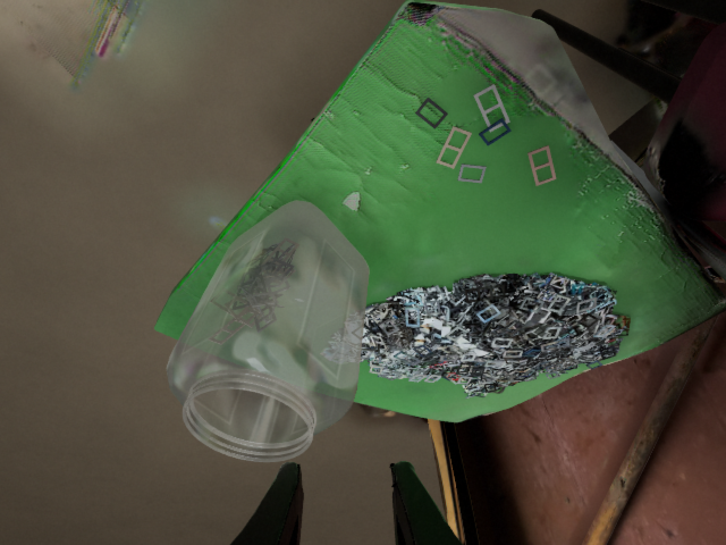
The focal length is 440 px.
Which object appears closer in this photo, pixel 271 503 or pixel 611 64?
pixel 271 503

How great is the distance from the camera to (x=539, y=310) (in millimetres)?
434

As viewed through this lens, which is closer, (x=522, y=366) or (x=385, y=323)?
(x=385, y=323)

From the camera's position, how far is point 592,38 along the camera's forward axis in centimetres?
56.6

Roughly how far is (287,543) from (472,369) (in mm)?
447

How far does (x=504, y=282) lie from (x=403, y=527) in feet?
1.103

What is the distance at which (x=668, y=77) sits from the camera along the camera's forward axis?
17.36 inches

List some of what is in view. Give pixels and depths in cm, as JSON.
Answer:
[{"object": "clear plastic jar", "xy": [289, 360], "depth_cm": 25.8}, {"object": "brown pole", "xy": [655, 424], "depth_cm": 59.1}]

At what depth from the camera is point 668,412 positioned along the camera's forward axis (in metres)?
0.593

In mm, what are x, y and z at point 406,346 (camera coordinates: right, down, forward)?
(47, 80, 474)

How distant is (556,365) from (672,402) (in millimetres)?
208

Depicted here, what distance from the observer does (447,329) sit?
17.53 inches

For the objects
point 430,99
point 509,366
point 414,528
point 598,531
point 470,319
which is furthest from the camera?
point 598,531

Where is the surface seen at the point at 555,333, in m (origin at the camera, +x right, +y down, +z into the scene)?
(0.197, 0.062, 0.457)

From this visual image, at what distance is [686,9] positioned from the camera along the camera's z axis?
0.389 m

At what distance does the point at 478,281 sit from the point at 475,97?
0.169 meters

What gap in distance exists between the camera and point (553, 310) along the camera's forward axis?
1.398 ft

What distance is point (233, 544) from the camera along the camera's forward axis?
89 millimetres
